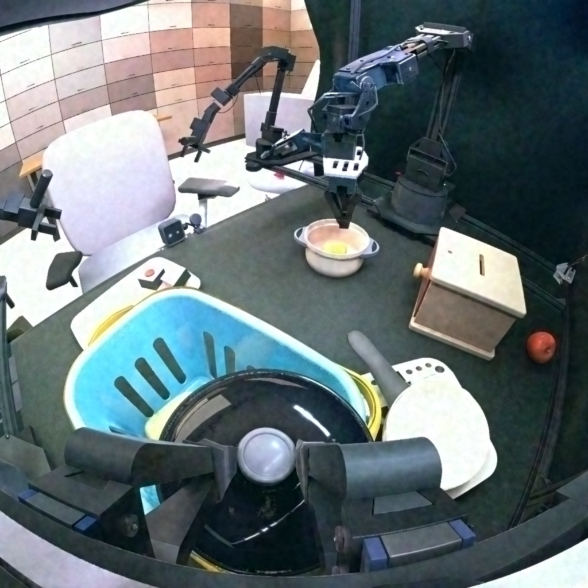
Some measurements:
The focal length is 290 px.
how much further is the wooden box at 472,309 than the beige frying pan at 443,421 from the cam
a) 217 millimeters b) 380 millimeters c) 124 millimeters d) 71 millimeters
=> d
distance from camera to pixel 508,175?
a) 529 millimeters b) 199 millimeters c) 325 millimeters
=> a
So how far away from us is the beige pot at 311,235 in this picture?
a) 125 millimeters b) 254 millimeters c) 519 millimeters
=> c
